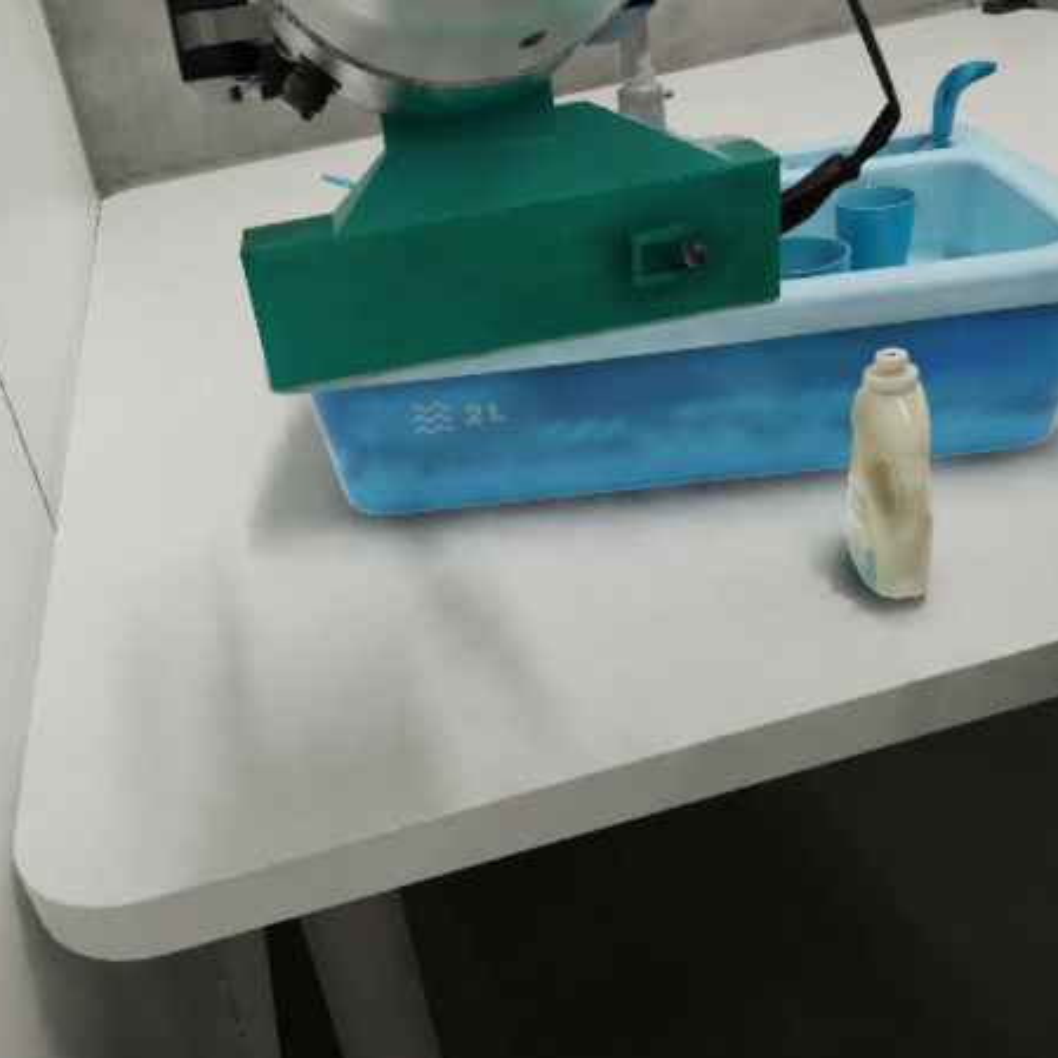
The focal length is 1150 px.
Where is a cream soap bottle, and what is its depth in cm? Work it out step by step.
Position in the image: (889, 569)
Opposite edges: (890, 348), (890, 596)
Size in the image = 596 − 348 = 248 px
Physical size ≈ 9.6 cm
Distance from the camera = focal length × physical size ÷ size in the image = 1150 × 9.6 ÷ 248 = 44.5 cm
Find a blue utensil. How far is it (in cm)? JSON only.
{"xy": [953, 90], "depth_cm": 63.5}
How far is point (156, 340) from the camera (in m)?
0.895
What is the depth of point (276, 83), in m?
0.375
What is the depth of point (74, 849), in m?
0.411
